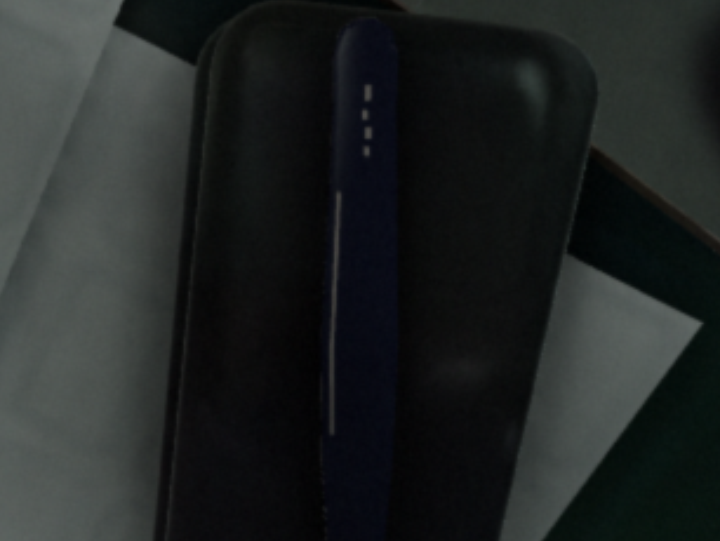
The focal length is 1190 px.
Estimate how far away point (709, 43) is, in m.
0.938
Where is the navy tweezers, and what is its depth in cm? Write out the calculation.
Location: (368, 354)
Endpoints: (320, 385), (395, 385)
Apparent size = 395 - 320 = 75 px
Real size ≈ 1.1 cm
Depth = focal length · real size / apparent size = 1190 · 1.1 / 75 = 17.5 cm
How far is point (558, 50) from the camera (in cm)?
16.3
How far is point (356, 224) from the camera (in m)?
0.166
